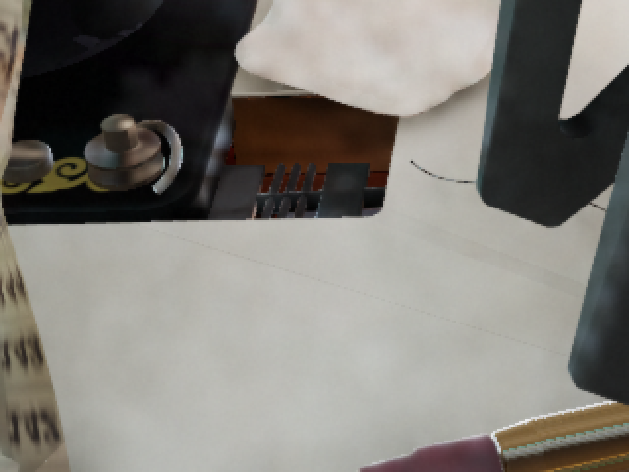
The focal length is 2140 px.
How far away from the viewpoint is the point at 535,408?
327mm

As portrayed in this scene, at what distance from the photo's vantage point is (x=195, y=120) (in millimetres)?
406

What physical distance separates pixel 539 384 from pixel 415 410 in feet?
0.065

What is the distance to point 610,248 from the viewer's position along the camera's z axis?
0.858ft

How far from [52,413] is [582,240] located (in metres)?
0.104

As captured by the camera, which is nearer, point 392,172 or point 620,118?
point 620,118

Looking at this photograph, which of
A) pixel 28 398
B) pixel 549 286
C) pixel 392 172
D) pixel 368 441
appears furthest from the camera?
pixel 392 172

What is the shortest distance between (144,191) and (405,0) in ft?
0.231

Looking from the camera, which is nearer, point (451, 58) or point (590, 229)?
point (590, 229)

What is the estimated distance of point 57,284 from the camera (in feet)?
1.211

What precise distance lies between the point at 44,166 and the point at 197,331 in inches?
2.29

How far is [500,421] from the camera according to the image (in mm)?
326

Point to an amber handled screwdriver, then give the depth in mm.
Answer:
(567, 471), 303 mm

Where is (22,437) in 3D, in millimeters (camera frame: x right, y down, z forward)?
(-41, 29, 305)

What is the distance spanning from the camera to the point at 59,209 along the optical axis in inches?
15.19

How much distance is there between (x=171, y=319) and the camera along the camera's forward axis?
1.171ft

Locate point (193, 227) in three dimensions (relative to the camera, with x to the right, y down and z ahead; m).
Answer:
(-0.021, -0.002, 0.379)

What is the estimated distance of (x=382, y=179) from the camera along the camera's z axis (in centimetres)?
42.2
